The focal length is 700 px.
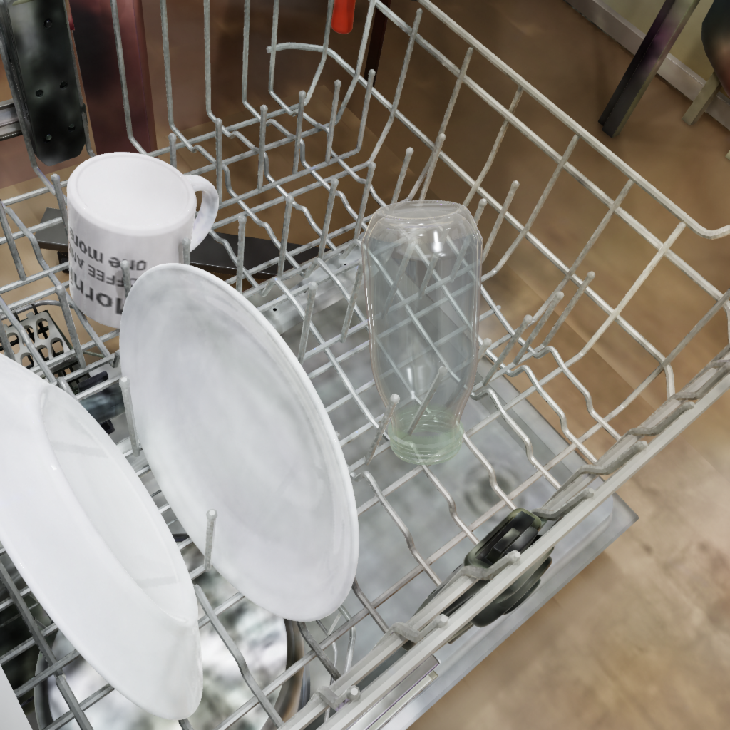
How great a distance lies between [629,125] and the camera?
5.944ft

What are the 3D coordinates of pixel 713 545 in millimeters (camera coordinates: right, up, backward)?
(587, -303, -1181)

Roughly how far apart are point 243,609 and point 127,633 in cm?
33.2

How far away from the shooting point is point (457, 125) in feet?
5.535

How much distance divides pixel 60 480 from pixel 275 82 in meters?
1.558

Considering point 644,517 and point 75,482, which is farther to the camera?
point 644,517

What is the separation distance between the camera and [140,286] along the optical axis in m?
0.371

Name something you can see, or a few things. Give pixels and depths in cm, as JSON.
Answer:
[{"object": "clear glass container", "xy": [435, 326], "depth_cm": 42.1}, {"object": "dishwasher rack", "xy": [499, 580], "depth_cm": 27.3}, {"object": "white plate", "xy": [69, 559], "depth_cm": 25.9}]

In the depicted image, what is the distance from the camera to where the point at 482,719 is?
0.969m

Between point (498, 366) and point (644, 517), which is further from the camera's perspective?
point (644, 517)

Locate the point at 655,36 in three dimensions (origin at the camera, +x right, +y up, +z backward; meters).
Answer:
(0.645, 0.731, -1.559)

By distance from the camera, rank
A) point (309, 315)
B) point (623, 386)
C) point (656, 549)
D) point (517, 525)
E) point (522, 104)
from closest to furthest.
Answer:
point (517, 525)
point (309, 315)
point (656, 549)
point (623, 386)
point (522, 104)

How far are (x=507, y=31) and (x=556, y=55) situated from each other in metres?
0.154

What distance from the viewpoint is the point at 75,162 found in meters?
1.410

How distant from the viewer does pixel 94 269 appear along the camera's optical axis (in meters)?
0.471

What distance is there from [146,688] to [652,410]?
1.214 m

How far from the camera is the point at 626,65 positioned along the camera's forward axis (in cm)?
197.0

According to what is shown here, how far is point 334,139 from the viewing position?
1.583 metres
